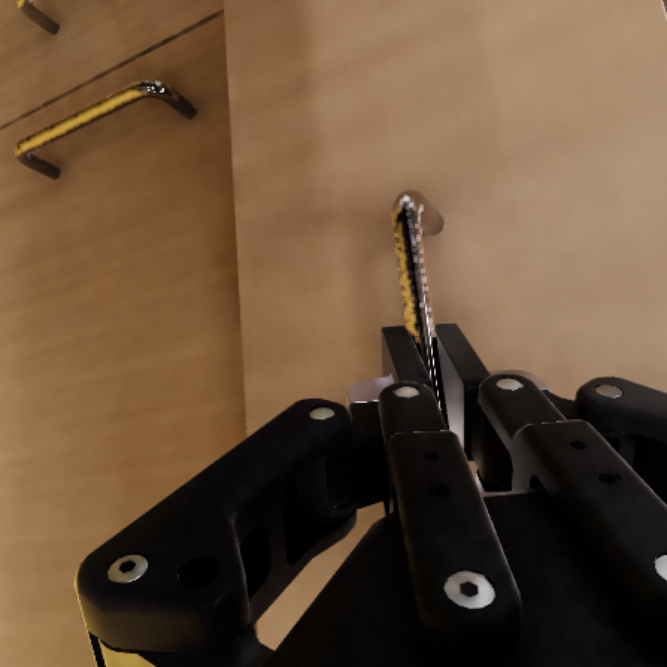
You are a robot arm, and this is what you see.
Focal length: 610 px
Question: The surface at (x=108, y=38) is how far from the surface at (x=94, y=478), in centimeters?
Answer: 25.4 centimeters

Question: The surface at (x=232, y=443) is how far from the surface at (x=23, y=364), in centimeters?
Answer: 15.0 centimeters

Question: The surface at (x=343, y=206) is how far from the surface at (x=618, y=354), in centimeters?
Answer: 10.2 centimeters

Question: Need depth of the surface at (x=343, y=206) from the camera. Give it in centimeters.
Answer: 21.6 centimeters

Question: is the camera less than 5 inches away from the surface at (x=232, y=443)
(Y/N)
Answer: N

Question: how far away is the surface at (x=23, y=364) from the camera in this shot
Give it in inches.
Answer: 13.2 inches

